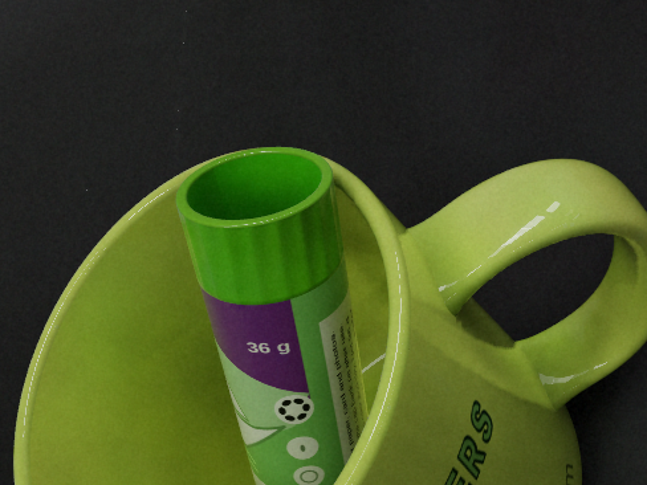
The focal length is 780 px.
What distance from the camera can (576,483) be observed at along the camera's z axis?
17.5 centimetres

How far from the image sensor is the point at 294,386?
13.7 centimetres

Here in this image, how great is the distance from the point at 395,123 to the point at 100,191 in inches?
5.91

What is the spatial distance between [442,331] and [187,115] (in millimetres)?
239

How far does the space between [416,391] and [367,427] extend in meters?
0.010

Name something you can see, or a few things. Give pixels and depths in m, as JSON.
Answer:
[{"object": "green glue stick", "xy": [267, 228], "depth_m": 0.120}]

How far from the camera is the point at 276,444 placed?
14.6cm

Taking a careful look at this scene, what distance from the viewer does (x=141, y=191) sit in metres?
0.333

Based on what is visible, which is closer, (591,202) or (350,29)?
(591,202)

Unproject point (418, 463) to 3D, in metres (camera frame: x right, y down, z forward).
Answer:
(0.014, 0.033, 0.116)

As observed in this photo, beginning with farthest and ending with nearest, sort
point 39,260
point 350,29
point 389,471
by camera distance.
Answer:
point 39,260
point 350,29
point 389,471

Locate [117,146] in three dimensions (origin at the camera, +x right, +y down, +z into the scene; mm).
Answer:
(-95, -44, 360)

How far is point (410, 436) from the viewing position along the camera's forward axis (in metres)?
0.113

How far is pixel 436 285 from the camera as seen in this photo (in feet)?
0.429

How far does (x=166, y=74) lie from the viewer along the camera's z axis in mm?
365

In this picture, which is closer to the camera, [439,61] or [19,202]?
[439,61]

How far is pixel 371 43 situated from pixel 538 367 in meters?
0.161

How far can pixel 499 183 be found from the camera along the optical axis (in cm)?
13.4
